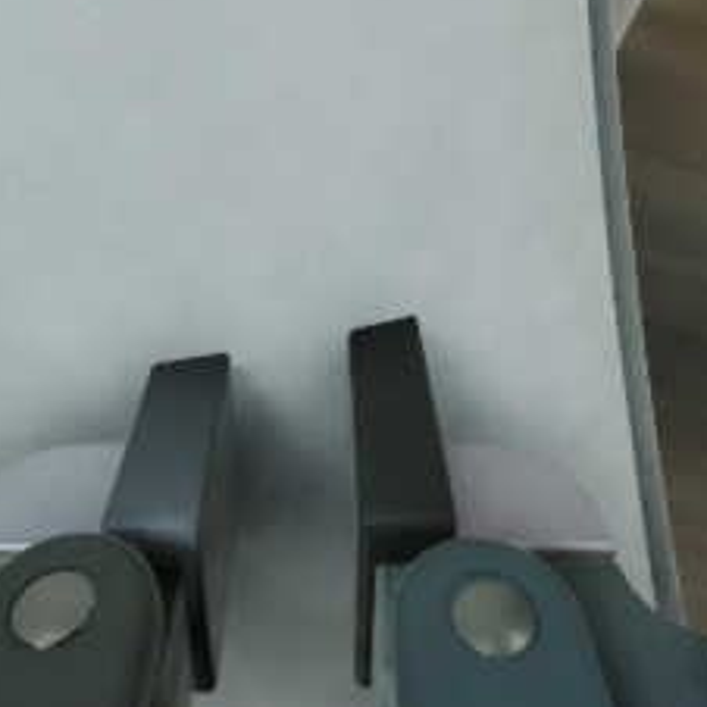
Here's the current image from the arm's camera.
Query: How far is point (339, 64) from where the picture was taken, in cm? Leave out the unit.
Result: 6.0
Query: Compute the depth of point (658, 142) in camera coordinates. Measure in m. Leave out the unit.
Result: 0.757
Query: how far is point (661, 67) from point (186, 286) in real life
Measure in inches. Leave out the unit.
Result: 30.5
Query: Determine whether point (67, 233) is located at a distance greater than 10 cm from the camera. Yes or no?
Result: No.
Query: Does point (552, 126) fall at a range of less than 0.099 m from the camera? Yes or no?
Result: Yes.
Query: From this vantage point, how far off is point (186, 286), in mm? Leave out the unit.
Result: 65
